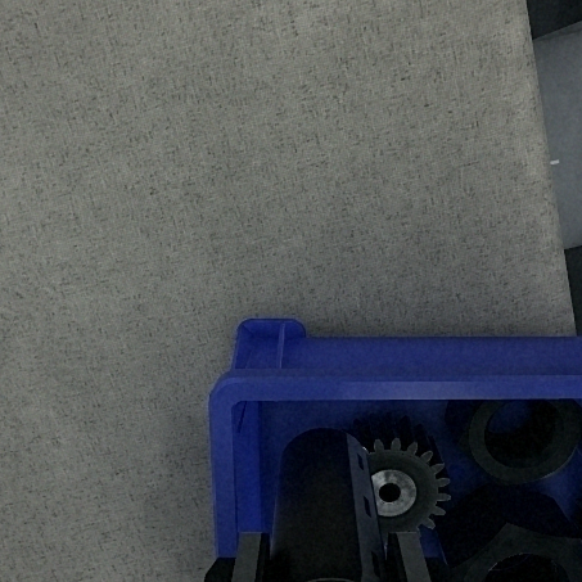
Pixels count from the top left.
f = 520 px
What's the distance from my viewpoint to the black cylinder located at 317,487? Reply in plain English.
It's 14.6 centimetres away.
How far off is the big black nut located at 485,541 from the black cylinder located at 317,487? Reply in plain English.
About 11.2 centimetres, straight-line.
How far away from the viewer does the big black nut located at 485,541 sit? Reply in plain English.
Estimated at 21.8 centimetres.
